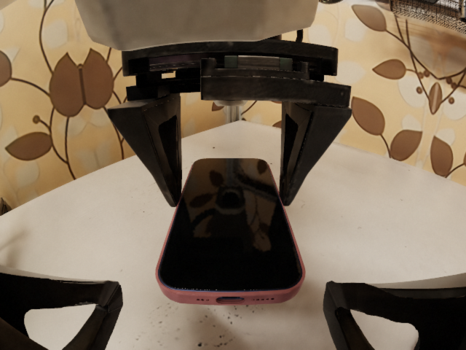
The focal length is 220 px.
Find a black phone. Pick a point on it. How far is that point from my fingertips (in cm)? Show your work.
Where the fingertips would meet: pixel (220, 303), depth: about 8.3 cm
Black phone: pixel (212, 240), depth: about 11.5 cm
Forward = object depth - fingertip depth = 11.5 - 8.3 = 3.2 cm
Right of the fingertips: about -0.6 cm
Down from the fingertips: about -2.0 cm
Total distance = sqrt(forward^2 + right^2 + down^2) = sqrt(3.2^2 + (-0.6)^2 + (-2.0)^2) = 3.8 cm
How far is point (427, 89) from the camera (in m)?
0.323
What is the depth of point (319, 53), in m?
0.079
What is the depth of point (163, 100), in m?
0.115
